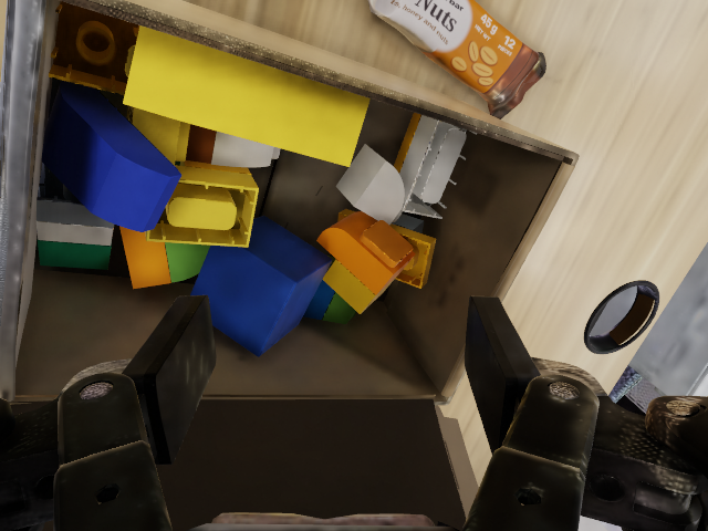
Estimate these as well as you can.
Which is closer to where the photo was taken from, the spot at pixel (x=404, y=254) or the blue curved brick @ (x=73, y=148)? The blue curved brick @ (x=73, y=148)
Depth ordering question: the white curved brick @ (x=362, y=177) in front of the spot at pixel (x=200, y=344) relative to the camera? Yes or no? No
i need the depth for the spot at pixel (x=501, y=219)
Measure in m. 0.278 m
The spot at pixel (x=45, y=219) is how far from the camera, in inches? 9.0 in
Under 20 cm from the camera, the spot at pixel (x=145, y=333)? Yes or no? No
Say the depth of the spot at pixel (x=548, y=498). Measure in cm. 6.2 cm
